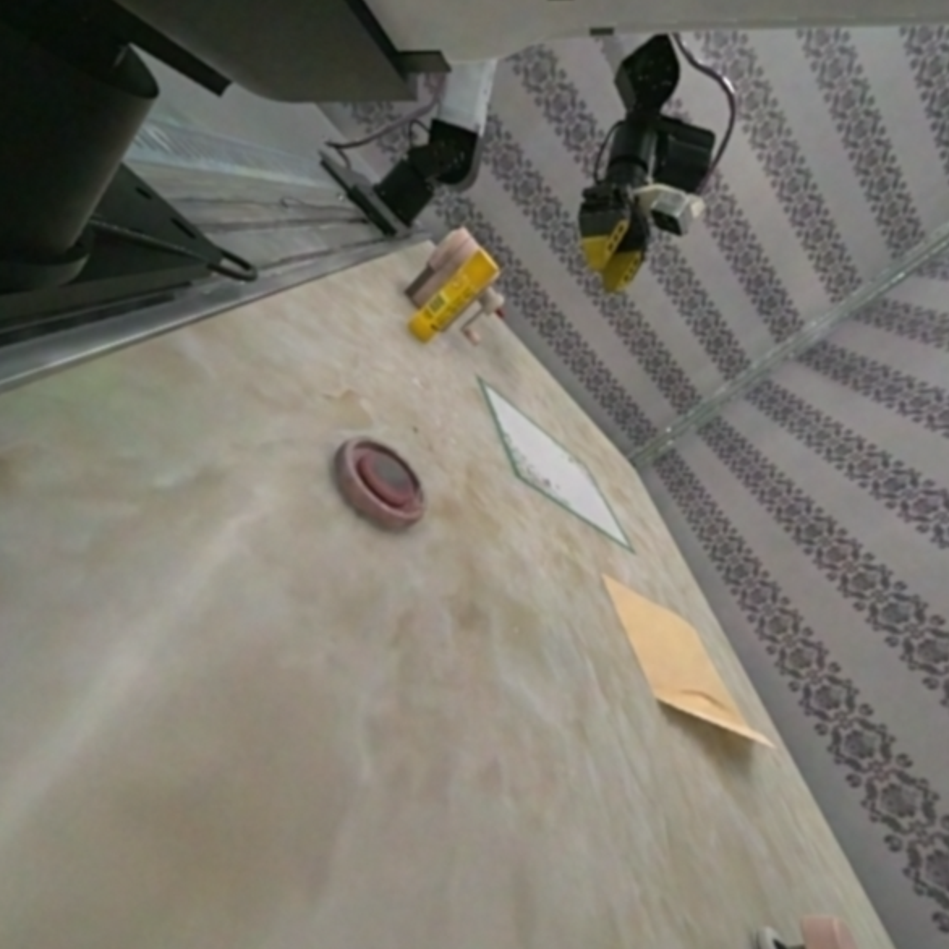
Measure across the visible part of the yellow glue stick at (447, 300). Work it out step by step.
Actual size: about 7.0 cm
Edges: (413, 335), (468, 280)
Size in pixels = sqrt((468 - 413)^2 + (335 - 280)^2) = 78 px
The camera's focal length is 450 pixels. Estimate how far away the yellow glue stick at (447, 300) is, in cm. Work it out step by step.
Depth = focal length * actual size / size in pixels = 450 * 7.0 / 78 = 40.4 cm
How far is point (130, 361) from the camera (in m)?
0.156
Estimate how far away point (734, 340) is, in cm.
106.4
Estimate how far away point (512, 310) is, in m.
1.018
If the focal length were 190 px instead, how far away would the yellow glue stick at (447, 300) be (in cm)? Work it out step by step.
Depth = focal length * actual size / size in pixels = 190 * 7.0 / 78 = 17.1 cm
